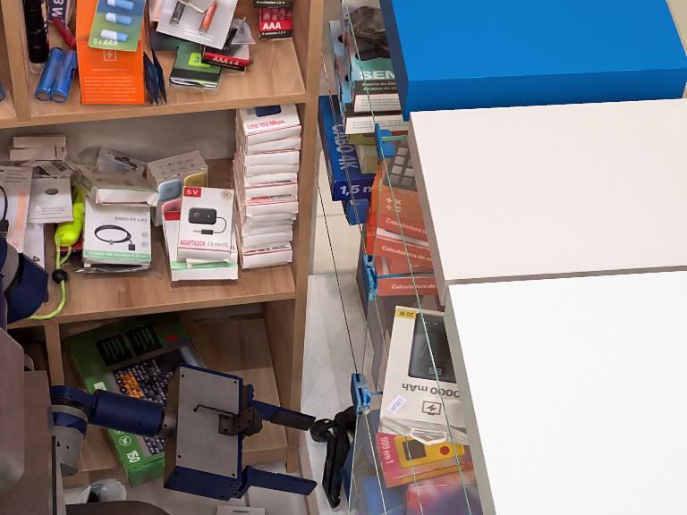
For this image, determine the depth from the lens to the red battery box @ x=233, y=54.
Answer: I'd say 1.91 meters.
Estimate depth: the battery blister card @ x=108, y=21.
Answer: The depth is 1.82 meters.
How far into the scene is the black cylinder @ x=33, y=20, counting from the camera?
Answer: Estimated at 1.86 meters.
